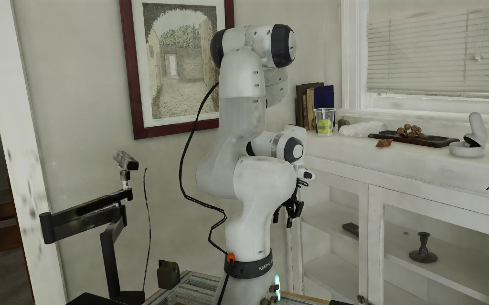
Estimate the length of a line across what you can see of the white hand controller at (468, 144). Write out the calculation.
Physical size ~ 11.4 cm
Edge pixels: (461, 156), (483, 123)
Apparent size = sqrt((483 - 461)**2 + (156 - 123)**2) = 40 px
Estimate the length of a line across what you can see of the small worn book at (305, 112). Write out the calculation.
Physical size ~ 16.6 cm
Edge pixels: (304, 94), (307, 130)
Apparent size = sqrt((307 - 304)**2 + (130 - 94)**2) = 36 px
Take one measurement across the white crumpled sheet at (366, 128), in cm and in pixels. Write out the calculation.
Physical size ~ 19.2 cm
Edge pixels: (339, 132), (387, 126)
Apparent size = sqrt((387 - 339)**2 + (132 - 126)**2) = 48 px
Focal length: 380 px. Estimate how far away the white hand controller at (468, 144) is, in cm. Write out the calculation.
Distance = focal length * physical size / apparent size = 380 * 11.4 / 40 = 108.3 cm
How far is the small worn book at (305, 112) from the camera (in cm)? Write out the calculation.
Distance = focal length * physical size / apparent size = 380 * 16.6 / 36 = 175.2 cm
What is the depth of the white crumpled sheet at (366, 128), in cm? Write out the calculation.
Distance = focal length * physical size / apparent size = 380 * 19.2 / 48 = 152.0 cm
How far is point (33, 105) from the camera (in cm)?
124.2
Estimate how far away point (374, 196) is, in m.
1.382
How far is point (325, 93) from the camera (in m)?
1.759
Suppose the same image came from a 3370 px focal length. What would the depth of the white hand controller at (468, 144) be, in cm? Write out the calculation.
Distance = focal length * physical size / apparent size = 3370 * 11.4 / 40 = 960.5 cm
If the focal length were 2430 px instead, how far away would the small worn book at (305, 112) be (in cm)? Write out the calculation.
Distance = focal length * physical size / apparent size = 2430 * 16.6 / 36 = 1120.5 cm
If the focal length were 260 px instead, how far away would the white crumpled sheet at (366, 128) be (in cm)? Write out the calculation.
Distance = focal length * physical size / apparent size = 260 * 19.2 / 48 = 104.0 cm
